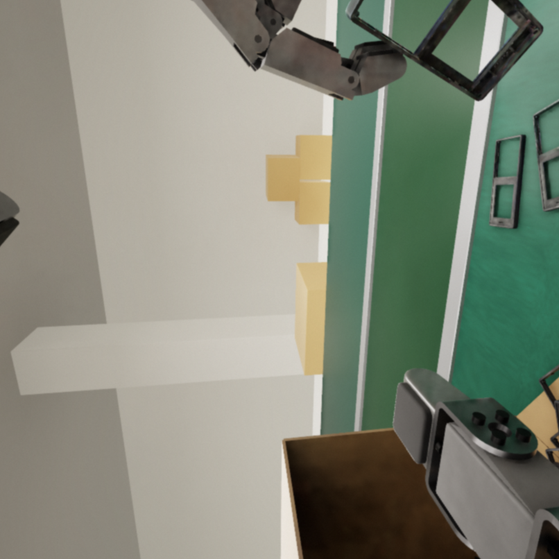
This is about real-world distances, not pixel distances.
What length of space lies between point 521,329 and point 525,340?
0.050 ft

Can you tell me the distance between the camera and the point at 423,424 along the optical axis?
12.9 centimetres

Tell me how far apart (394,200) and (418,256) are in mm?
185

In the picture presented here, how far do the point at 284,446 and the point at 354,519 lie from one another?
0.191 m

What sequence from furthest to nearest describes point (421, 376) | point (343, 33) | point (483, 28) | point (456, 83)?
point (343, 33) → point (483, 28) → point (456, 83) → point (421, 376)

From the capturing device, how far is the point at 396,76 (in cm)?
20.2

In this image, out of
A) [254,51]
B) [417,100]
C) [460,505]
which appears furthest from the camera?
[417,100]

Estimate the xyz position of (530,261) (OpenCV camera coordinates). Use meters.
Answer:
(0.335, -0.024, 0.469)

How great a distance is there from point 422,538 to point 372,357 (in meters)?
0.563

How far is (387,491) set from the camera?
21.25 inches

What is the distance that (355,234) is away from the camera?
1217 millimetres

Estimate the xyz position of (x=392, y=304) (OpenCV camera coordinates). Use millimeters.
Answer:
(297, 63, 942)

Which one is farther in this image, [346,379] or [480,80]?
[346,379]

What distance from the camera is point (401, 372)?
35.88 inches

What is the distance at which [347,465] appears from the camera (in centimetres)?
51.1

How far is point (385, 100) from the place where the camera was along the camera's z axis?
902 mm

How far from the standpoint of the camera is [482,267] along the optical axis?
0.569 meters

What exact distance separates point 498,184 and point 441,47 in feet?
1.071

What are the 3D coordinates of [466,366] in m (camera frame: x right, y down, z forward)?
(0.326, 0.149, 0.633)

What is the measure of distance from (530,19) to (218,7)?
182mm

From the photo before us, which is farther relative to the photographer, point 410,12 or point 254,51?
point 410,12

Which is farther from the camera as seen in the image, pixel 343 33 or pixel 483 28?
pixel 343 33

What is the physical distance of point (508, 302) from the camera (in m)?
0.518
